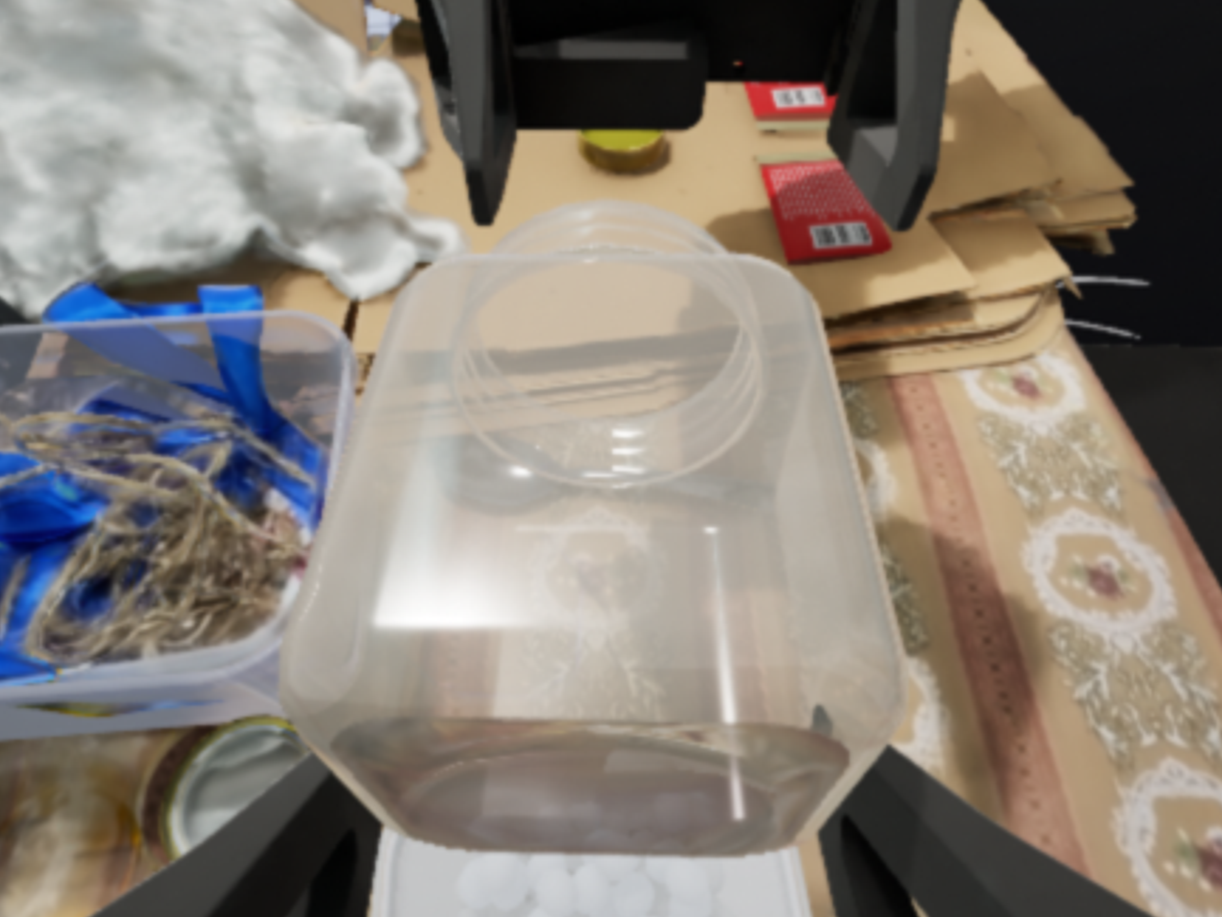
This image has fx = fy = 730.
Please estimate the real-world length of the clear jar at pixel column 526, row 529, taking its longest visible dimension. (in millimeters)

95

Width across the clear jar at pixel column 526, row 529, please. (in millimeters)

56

